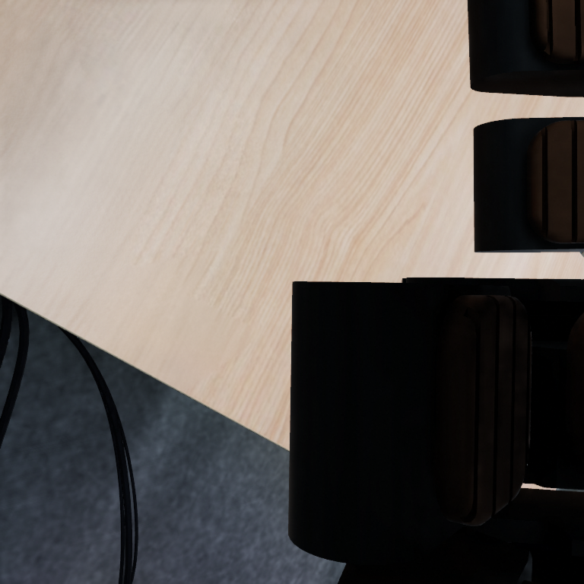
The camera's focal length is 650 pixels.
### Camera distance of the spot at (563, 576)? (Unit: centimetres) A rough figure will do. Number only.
7

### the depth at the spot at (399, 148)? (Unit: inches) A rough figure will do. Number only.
14

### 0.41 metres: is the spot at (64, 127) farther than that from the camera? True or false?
False

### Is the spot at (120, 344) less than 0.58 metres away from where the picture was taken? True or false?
True

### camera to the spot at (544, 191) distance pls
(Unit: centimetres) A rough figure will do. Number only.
9

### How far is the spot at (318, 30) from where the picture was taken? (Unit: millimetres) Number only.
318

